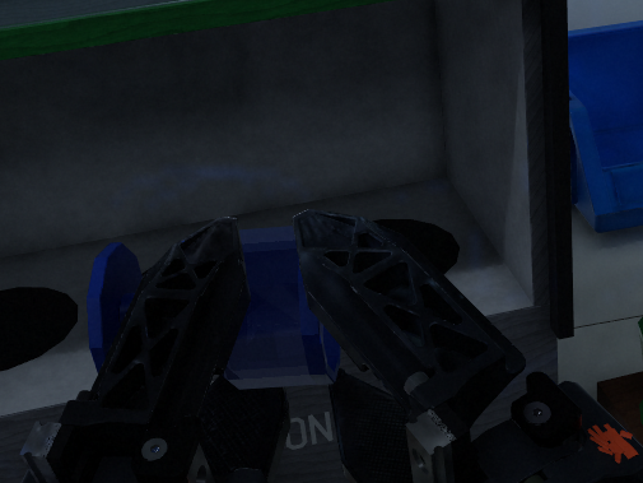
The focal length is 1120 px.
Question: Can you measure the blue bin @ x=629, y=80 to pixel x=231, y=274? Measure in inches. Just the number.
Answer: 22.2

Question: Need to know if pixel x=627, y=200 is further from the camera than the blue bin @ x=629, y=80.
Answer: No

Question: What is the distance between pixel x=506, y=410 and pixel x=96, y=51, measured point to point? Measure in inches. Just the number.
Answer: 9.9

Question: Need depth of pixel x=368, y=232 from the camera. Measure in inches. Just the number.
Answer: 10.8

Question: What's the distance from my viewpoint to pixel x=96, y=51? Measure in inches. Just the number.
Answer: 20.8

